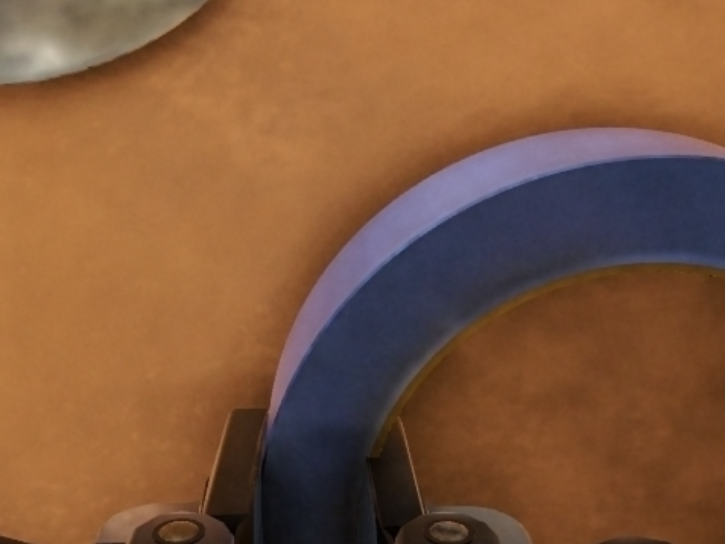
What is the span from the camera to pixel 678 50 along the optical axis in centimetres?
15.0

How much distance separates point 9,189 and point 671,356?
0.118m

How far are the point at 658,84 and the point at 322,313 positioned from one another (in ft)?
0.234

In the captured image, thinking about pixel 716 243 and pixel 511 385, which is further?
pixel 511 385

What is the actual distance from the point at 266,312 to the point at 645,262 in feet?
0.212

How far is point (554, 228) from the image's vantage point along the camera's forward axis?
0.382 feet

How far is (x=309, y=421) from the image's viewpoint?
123mm

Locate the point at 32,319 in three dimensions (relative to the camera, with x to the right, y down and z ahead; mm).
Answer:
(-57, 8, 152)

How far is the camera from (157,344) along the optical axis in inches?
6.08

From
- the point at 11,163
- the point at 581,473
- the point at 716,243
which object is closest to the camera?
the point at 716,243

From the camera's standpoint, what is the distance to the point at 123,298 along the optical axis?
0.152 m

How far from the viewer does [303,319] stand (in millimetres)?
137

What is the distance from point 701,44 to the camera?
0.150m

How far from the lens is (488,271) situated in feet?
0.386

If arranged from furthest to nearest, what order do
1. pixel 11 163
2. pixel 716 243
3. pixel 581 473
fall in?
1. pixel 581 473
2. pixel 11 163
3. pixel 716 243

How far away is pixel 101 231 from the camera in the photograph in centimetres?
14.8

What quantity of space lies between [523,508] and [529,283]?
6.4 cm

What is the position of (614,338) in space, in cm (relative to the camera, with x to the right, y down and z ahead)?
(4.4, 1.2, 16.0)

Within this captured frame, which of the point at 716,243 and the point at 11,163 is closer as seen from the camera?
the point at 716,243

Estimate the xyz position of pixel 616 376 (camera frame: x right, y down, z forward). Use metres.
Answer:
(0.045, 0.018, 0.161)

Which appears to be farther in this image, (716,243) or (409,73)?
(409,73)

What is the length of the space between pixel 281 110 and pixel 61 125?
0.036 meters

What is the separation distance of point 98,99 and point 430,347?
6.9cm
